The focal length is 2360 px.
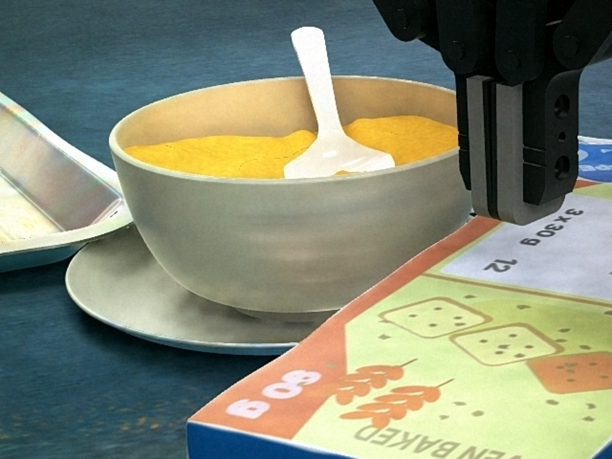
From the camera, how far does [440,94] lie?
76.3 centimetres

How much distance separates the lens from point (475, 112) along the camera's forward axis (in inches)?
23.32

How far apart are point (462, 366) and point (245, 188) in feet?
0.42

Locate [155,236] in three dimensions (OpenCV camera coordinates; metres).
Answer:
(-0.045, 0.002, 0.711)

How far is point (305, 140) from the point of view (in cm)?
75.7

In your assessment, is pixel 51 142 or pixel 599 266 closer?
pixel 599 266

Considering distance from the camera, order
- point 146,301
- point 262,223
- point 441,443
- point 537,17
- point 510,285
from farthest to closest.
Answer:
point 146,301
point 262,223
point 510,285
point 537,17
point 441,443

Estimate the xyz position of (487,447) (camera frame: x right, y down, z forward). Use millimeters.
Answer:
(40, 49, 526)

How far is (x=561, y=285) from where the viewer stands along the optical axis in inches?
24.47

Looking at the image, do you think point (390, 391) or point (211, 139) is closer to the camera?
point (390, 391)

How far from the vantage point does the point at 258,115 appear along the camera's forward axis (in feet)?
2.58

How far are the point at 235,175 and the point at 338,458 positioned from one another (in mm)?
217

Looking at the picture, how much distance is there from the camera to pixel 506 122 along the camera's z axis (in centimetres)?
58.6

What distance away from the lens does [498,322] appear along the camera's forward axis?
598 mm

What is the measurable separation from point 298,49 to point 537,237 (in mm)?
170

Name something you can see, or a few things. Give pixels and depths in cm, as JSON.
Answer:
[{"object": "white spoon", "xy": [339, 146], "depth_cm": 74.5}]

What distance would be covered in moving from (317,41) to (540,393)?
0.28m

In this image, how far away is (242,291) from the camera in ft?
2.30
